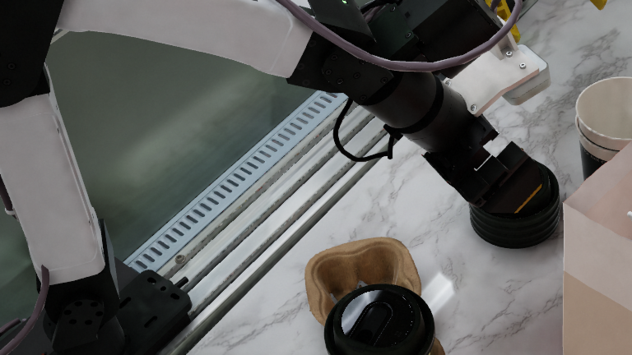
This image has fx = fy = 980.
Q: Which lies at the greater depth: the black stacked cup lid @ (x=500, y=245) or the surface at (x=606, y=34)?
A: The surface at (x=606, y=34)
Q: Depth reading at the surface at (x=117, y=131)?
A: 120.3 cm
Q: Please verify whether the lens is less than 80 cm from the surface at (x=213, y=268).
A: No
